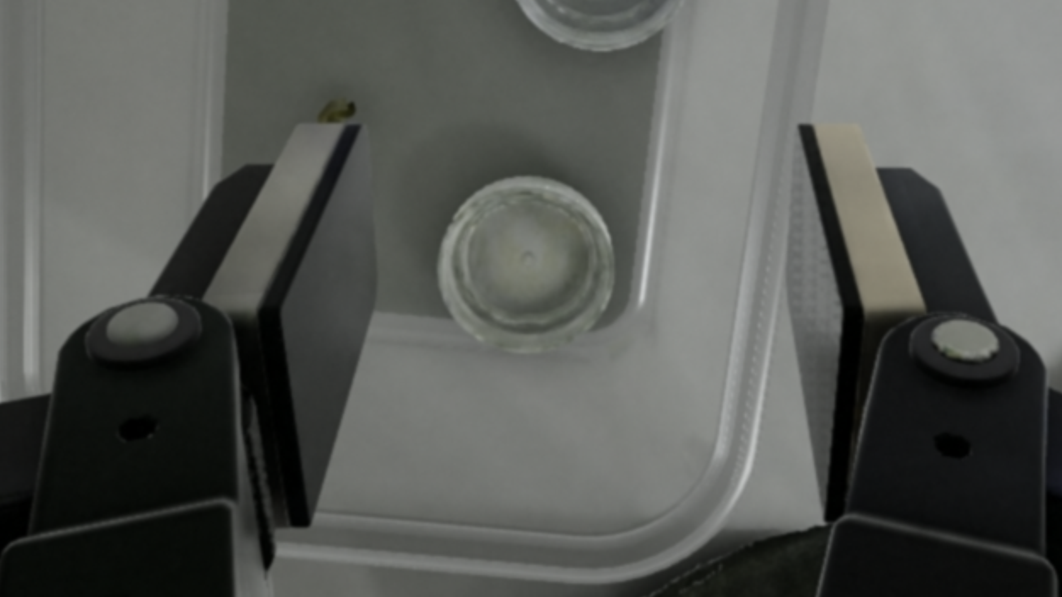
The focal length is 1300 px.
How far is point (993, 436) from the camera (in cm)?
8.4
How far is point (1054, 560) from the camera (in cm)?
9.0
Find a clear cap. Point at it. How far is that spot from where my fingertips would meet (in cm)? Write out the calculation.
Where the fingertips would meet: at (581, 190), depth ≈ 14.0 cm
Clear cap: at (531, 236), depth ≈ 24.2 cm
Ahead = object depth - fingertip depth = 24.2 - 14.0 = 10.2 cm
Right of the fingertips ≈ -1.3 cm
Down from the fingertips ≈ 1.4 cm
Distance = √(ahead² + right² + down²) = √(10.2² + (-1.3)² + 1.4²) = 10.4 cm
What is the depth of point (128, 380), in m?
0.09
